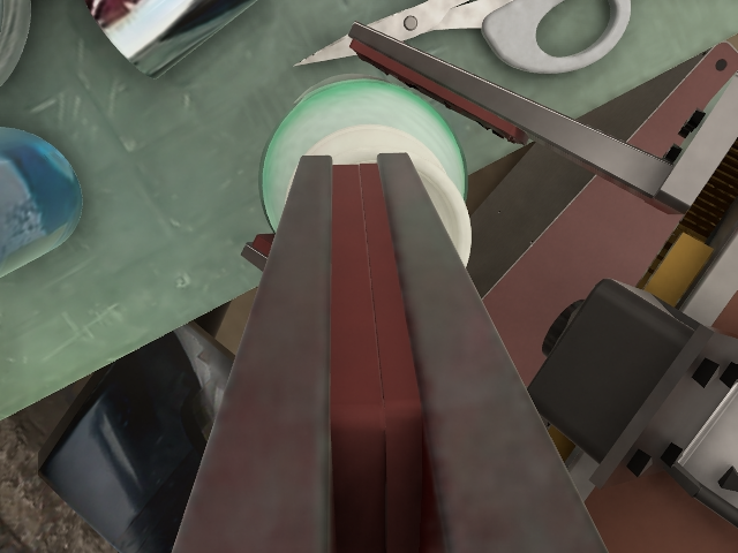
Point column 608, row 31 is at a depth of 258 mm.
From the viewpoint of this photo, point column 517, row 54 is 258 mm away.
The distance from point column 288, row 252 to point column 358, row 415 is 19 mm.
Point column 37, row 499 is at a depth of 641 mm.
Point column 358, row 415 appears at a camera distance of 35 mm.
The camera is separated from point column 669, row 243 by 134 mm.
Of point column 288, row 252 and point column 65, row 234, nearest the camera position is point column 288, row 252.
